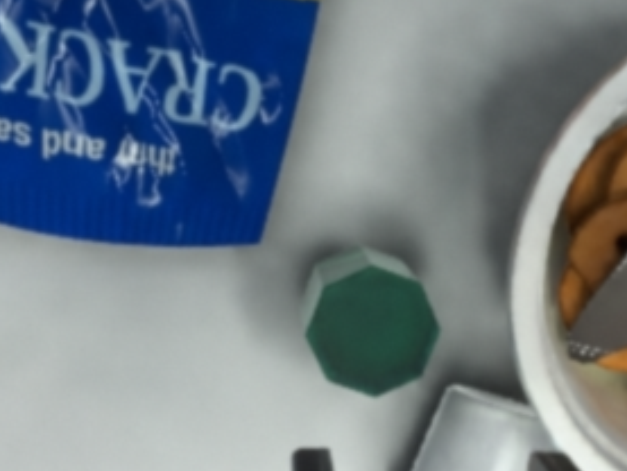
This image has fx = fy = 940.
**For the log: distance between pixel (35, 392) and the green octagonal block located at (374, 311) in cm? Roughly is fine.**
roughly 12 centimetres

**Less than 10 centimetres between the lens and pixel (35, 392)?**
no

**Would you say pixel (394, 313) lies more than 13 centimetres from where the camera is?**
yes

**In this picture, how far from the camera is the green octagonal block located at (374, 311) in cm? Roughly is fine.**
roughly 27 centimetres

